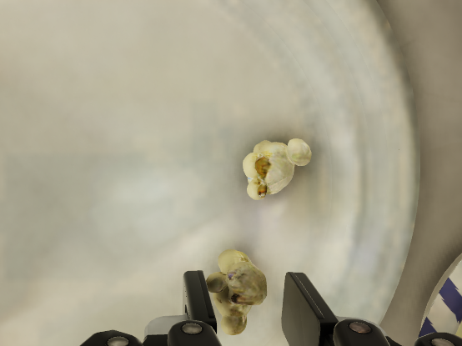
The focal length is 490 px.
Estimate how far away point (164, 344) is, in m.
0.124
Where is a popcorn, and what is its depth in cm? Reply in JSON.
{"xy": [269, 164], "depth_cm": 17.0}
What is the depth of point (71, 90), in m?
0.166
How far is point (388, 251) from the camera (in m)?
0.178
